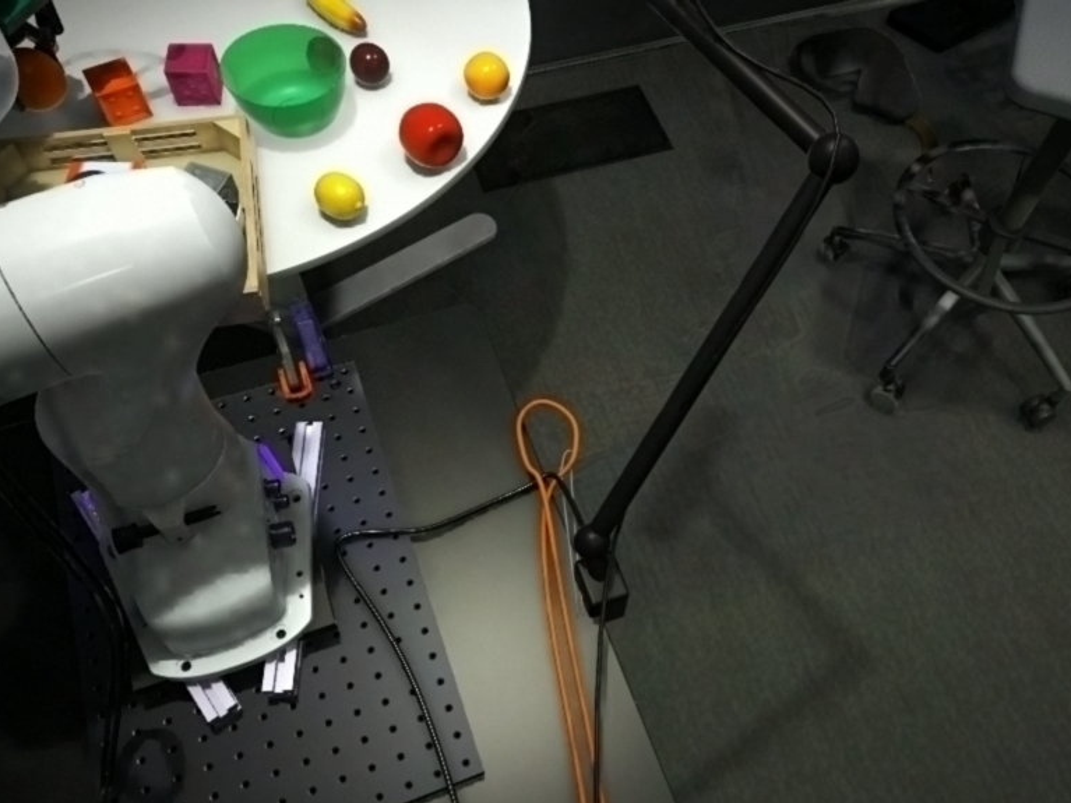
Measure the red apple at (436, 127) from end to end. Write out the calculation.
True span ≈ 7.8 cm
Edge pixels: (408, 156), (452, 112)
Span in pixels = sqrt((452 - 408)^2 + (156 - 112)^2) = 62 px
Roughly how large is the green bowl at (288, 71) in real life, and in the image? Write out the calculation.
True span ≈ 14.8 cm
Edge pixels: (222, 80), (344, 80)
Span in pixels = 344 - 222 = 122 px
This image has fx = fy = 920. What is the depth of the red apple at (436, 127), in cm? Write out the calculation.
Depth = focal length * true span / span in pixels = 920 * 7.8 / 62 = 115.7 cm
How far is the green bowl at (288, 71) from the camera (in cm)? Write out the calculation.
Depth = focal length * true span / span in pixels = 920 * 14.8 / 122 = 111.6 cm
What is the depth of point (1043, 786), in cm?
160.3
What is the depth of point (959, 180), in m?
2.151
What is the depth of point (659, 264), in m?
2.107
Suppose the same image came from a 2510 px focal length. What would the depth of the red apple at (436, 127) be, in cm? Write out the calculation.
Depth = focal length * true span / span in pixels = 2510 * 7.8 / 62 = 315.8 cm
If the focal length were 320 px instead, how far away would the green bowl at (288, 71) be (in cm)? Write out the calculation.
Depth = focal length * true span / span in pixels = 320 * 14.8 / 122 = 38.8 cm
